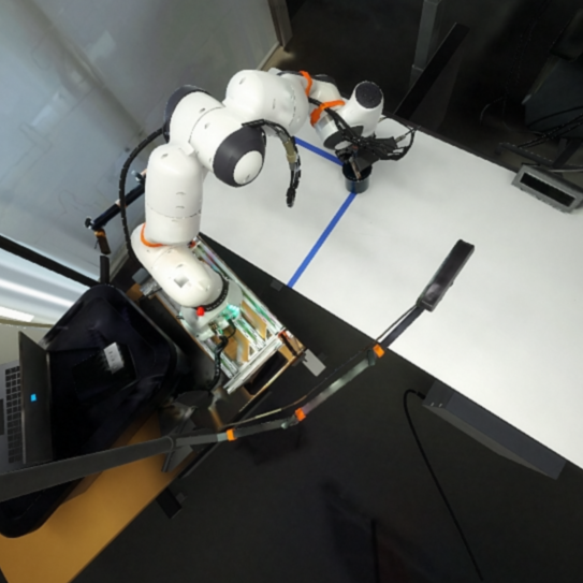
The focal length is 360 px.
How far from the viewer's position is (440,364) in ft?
3.634

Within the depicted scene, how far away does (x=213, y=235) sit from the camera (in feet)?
4.582

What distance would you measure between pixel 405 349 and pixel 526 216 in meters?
0.616

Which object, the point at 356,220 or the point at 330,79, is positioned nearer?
the point at 330,79

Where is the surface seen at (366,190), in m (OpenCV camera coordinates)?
(0.280, -0.372, 1.326)

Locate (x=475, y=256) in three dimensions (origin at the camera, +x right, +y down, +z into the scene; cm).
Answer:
(62.2, -11.9, 118.3)

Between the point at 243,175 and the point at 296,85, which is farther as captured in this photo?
the point at 296,85

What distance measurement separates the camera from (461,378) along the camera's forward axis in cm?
108.4

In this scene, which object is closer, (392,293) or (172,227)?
(172,227)

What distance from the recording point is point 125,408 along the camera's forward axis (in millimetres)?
955

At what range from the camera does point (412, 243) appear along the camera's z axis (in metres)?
1.237

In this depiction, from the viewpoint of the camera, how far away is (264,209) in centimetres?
138.5

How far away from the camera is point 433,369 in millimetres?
1108

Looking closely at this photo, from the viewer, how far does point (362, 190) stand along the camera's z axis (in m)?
1.308

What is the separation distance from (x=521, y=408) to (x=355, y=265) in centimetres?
68.2

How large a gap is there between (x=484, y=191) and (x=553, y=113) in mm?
586

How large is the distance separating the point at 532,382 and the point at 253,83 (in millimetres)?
1101
